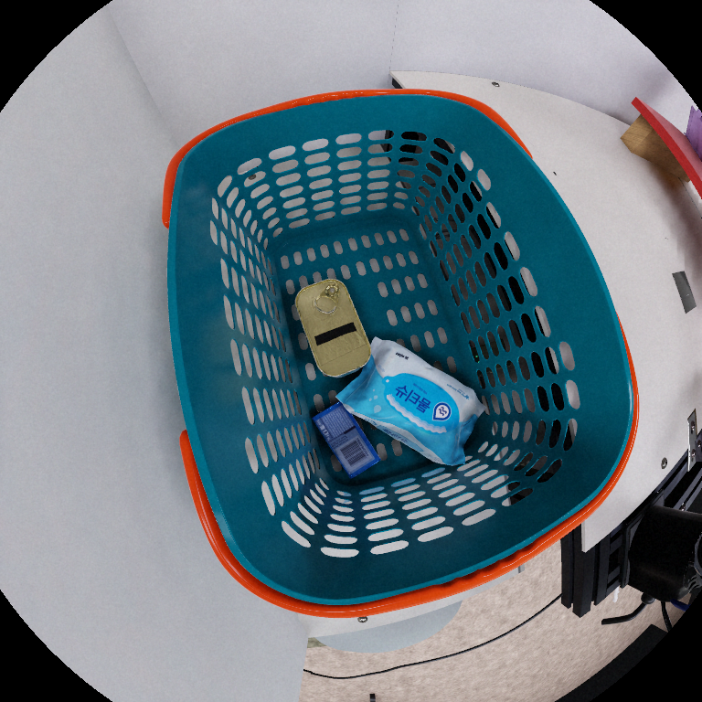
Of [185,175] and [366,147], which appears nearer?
[185,175]

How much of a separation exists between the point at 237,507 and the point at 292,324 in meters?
0.242

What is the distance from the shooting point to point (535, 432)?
0.221m

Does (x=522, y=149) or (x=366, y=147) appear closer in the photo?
(x=522, y=149)

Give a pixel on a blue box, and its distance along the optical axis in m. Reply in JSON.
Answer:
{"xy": [361, 450], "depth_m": 0.298}

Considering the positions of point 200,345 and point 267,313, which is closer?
point 200,345

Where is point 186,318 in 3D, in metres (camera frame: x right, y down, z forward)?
(-0.086, -0.017, 0.135)

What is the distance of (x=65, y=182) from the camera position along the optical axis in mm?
98

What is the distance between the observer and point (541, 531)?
0.410ft

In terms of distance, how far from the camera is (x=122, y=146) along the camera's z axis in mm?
159

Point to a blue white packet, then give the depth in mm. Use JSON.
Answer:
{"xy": [390, 392], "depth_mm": 275}

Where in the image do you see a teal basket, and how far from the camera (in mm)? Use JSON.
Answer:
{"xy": [213, 384], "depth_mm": 148}

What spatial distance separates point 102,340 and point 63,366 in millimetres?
42

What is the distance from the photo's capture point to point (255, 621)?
0.181m

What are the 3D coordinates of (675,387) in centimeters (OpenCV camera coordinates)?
(38.5, 4.3, 19.0)

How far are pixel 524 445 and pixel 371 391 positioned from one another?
0.516ft

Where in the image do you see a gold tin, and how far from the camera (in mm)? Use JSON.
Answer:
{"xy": [334, 359], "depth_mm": 287}

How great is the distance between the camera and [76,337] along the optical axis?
0.113m

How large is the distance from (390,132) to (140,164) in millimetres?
357

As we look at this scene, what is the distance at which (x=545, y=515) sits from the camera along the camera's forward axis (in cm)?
13.6

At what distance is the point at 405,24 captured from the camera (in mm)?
191
